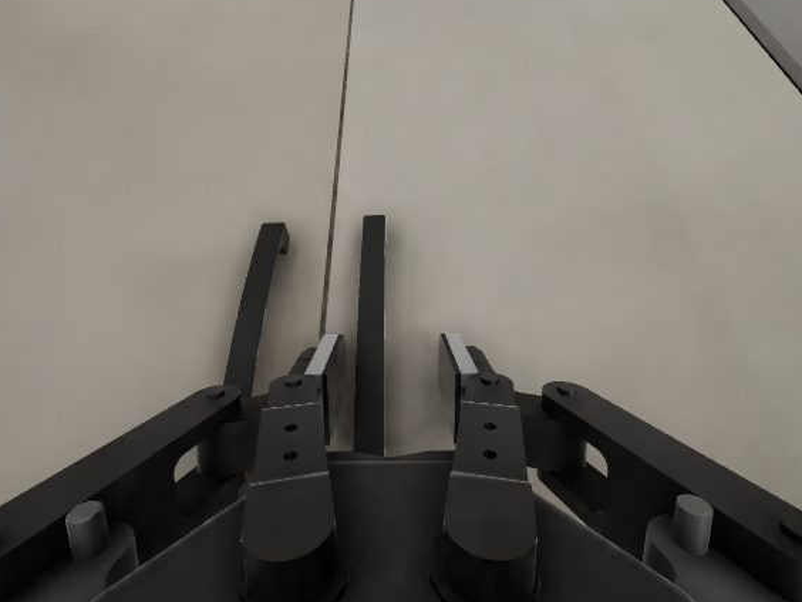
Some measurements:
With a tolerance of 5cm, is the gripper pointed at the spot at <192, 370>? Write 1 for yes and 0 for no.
0
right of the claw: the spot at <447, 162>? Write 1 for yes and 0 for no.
1
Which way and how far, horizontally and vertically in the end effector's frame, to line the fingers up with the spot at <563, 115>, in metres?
right 0.102m and up 0.104m
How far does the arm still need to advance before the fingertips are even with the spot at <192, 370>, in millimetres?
approx. 19mm
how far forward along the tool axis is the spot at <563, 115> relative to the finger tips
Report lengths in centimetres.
approx. 12.4cm
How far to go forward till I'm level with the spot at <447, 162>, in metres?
approx. 0.098m
